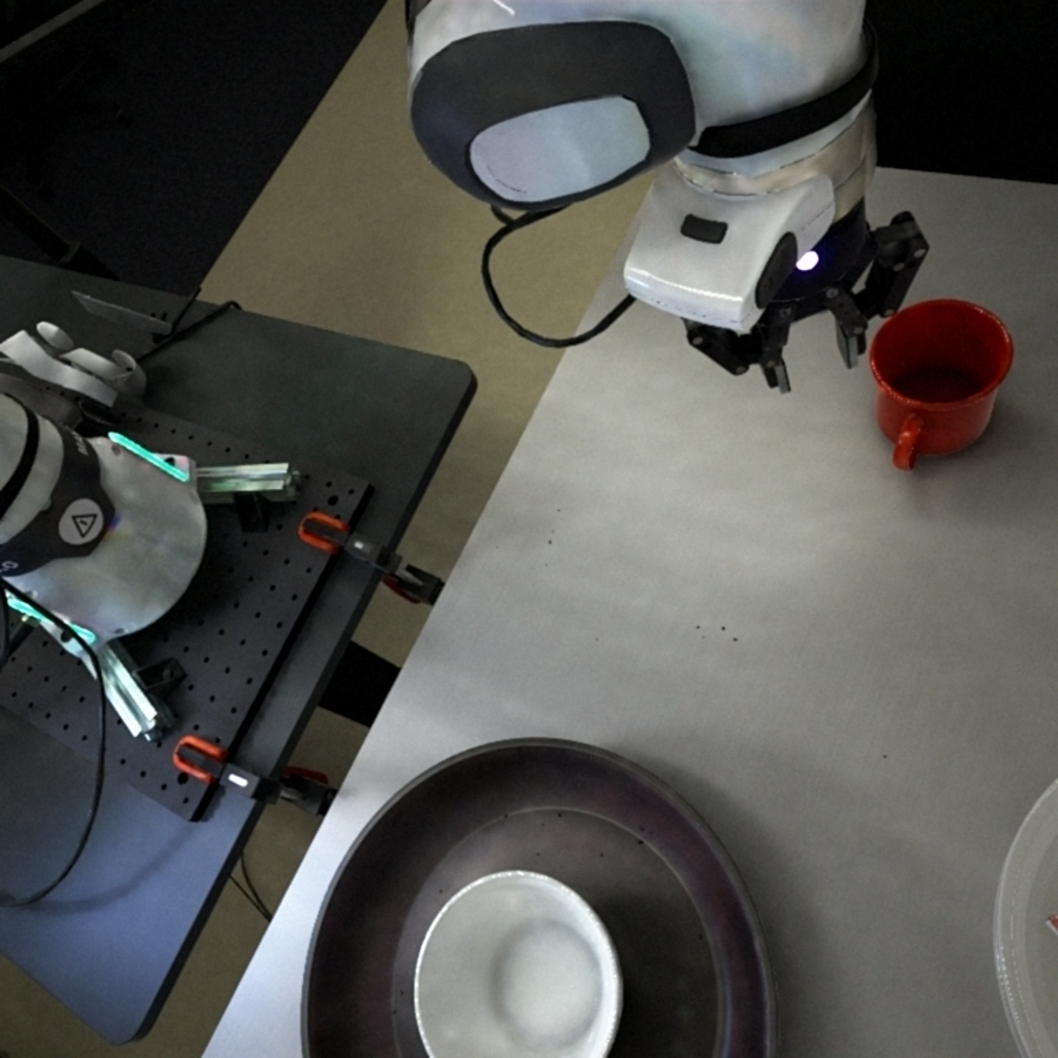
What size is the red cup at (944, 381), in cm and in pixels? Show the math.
True span ≈ 11.1 cm
Edge pixels: (915, 303), (968, 444)
Span in pixels = √((968 - 915)² + (444 - 303)²) = 151 px
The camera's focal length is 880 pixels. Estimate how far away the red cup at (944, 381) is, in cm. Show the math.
Depth = focal length × true span / span in pixels = 880 × 11.1 / 151 = 64.7 cm
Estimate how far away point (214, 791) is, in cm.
69.7
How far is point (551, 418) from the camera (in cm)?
79.1
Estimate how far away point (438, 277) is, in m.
2.204
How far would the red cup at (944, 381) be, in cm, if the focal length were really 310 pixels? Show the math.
Depth = focal length × true span / span in pixels = 310 × 11.1 / 151 = 22.8 cm
